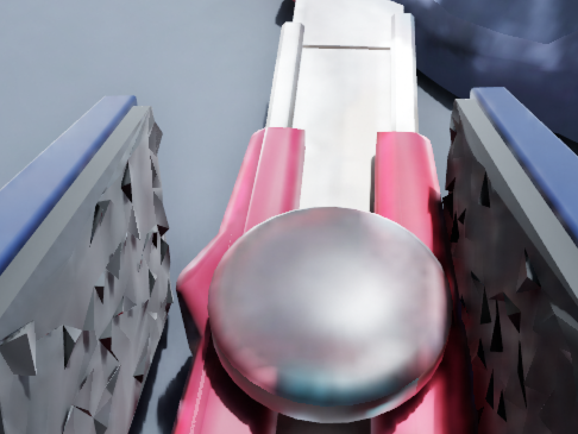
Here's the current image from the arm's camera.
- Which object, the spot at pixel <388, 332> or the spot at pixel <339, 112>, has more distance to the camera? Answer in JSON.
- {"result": "spot at pixel <339, 112>"}
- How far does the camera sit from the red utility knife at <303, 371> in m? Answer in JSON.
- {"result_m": 0.066}
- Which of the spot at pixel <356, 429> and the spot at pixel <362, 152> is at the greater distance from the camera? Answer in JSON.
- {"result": "spot at pixel <362, 152>"}
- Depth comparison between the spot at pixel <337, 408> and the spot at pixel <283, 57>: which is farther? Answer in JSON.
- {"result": "spot at pixel <283, 57>"}
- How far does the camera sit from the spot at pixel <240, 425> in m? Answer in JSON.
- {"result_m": 0.069}
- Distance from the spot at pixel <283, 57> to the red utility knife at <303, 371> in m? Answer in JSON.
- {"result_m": 0.058}
